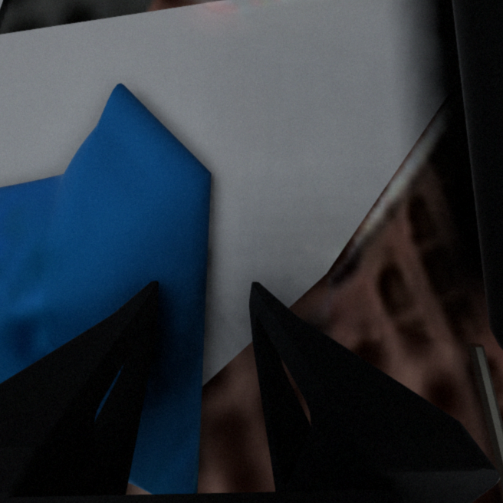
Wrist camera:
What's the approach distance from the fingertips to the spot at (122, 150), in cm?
3.4
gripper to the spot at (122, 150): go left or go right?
left
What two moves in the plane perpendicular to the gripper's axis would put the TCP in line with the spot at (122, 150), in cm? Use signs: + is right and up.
[-3.8, 5.6]
